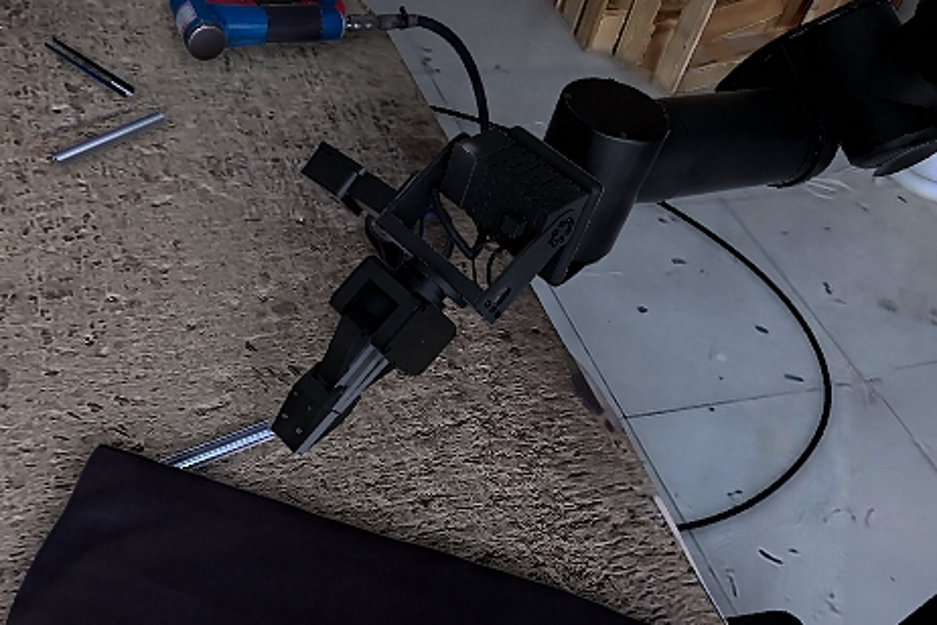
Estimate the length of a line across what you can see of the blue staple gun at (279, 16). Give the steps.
Physical size ≈ 28.2 cm
Opposite edges: (172, 15), (417, 18)
Apparent size = √((417 - 172)² + (18 - 15)²) = 245 px
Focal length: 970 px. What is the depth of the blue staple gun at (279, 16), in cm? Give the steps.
Depth = focal length · physical size / apparent size = 970 · 28.2 / 245 = 111.6 cm
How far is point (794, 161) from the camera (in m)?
0.738
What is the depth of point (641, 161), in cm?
65.5
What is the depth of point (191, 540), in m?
0.637
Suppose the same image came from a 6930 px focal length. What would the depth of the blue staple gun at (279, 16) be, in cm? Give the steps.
Depth = focal length · physical size / apparent size = 6930 · 28.2 / 245 = 797.7 cm
